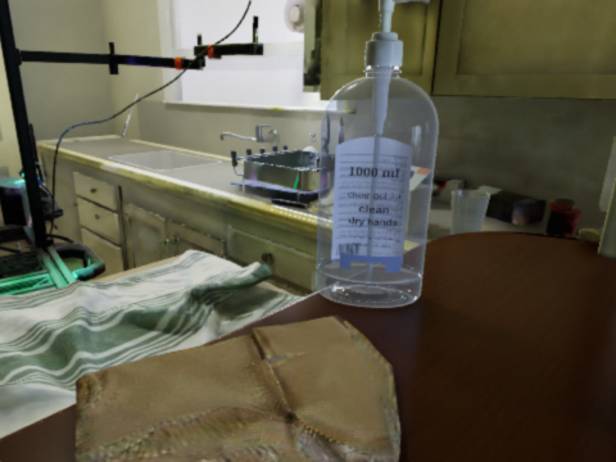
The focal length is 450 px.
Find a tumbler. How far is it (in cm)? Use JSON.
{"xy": [462, 221], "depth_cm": 102.9}
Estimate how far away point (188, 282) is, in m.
0.828
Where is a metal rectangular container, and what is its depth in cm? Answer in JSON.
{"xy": [280, 176], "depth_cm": 143.3}
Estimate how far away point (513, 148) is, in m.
1.336
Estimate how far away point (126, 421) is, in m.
0.272
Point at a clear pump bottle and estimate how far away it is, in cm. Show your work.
Pixel: (397, 117)
Opposite edges: (366, 306), (384, 66)
Size in pixels = √((384 - 366)² + (306 - 66)²) = 241 px
Actual size ≈ 20.6 cm
Depth = focal length × actual size / size in pixels = 450 × 20.6 / 241 = 38.5 cm
